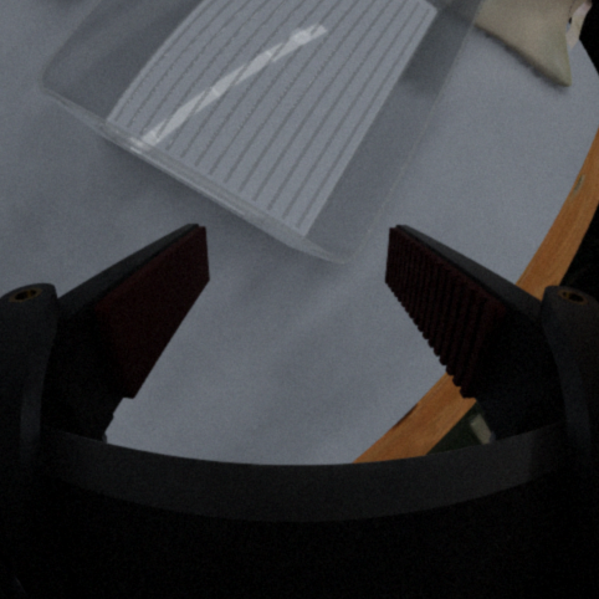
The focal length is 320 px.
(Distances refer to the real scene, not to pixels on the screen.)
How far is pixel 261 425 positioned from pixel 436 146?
0.238 meters

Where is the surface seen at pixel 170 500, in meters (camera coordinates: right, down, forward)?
(-0.009, 0.014, 0.019)

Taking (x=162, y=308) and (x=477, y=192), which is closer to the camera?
(x=162, y=308)

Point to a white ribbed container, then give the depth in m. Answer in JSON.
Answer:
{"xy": [267, 37], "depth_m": 0.157}

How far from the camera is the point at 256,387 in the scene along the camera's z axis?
8.24 inches

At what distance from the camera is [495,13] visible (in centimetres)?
16.4

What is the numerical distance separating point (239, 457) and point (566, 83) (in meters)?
0.484

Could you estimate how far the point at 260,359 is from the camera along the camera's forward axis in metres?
0.206

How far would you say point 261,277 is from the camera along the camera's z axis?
195mm

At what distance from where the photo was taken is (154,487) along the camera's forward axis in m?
0.019

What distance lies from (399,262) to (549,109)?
0.324 metres

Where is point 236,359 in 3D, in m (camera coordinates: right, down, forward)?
(-0.040, 0.039, 0.202)

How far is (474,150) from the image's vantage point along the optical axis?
0.699ft

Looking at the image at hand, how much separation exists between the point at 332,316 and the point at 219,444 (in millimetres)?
122

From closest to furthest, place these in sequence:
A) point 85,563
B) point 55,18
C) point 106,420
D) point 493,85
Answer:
point 85,563 < point 106,420 < point 55,18 < point 493,85

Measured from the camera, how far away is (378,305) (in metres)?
0.217

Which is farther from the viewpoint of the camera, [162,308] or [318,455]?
[318,455]

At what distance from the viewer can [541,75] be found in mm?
218
